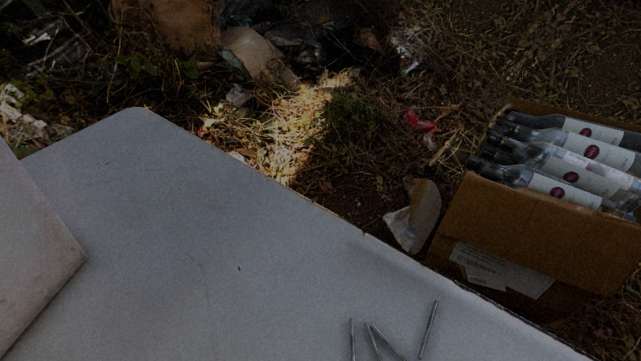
How far is the curved flattened debris at (420,196) from where the picture was taken? No need to be exact. 1.25 m.
Quick one: depth of pixel (7,212)? No need to be exact. 0.15 m.
How far away does pixel (516,150) sit from the point where this was shot? No need to be exact. 0.80 m.
Which one is less deep in the scene, pixel (617,256) or pixel (550,283)? Pixel (617,256).
Which is closer to where the photo was taken from, pixel (619,208) or pixel (535,289)? Pixel (619,208).
